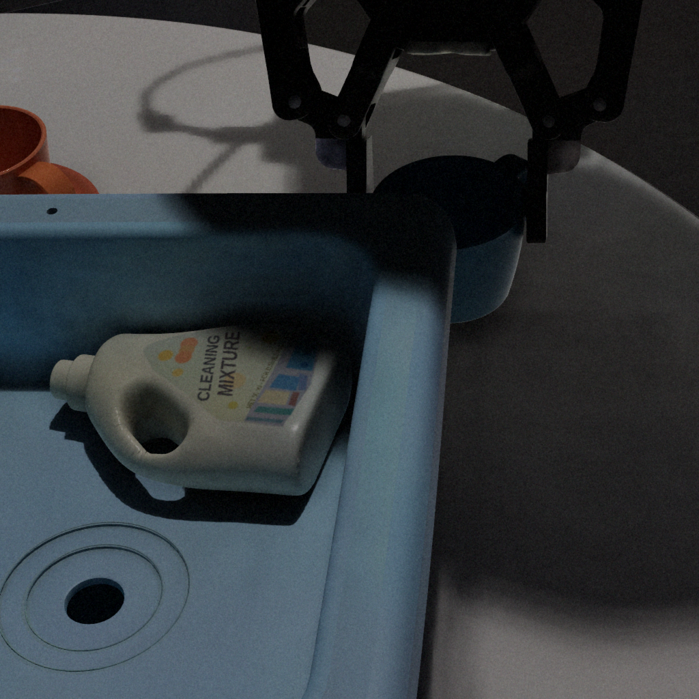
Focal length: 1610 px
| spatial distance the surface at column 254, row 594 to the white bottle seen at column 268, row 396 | 0.063m |
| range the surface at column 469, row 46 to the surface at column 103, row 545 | 0.219m |
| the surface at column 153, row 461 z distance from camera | 0.505m |
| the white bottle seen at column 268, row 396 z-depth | 0.507m |
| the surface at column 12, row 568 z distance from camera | 0.501m |
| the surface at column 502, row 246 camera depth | 0.585m |
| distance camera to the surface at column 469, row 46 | 0.575m |
